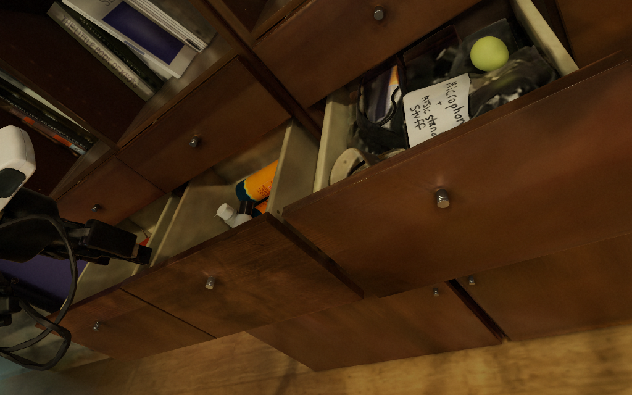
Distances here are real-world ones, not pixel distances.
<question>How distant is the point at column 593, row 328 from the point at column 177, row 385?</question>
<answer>188cm</answer>
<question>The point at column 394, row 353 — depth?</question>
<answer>128cm</answer>
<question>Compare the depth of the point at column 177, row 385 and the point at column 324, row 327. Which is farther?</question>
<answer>the point at column 177, row 385</answer>
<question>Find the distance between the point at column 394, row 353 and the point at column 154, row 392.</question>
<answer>151cm</answer>
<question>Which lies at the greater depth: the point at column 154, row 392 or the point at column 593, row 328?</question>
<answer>the point at column 154, row 392</answer>
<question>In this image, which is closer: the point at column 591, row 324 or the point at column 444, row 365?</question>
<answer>the point at column 591, row 324</answer>
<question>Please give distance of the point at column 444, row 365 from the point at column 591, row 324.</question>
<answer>43cm</answer>
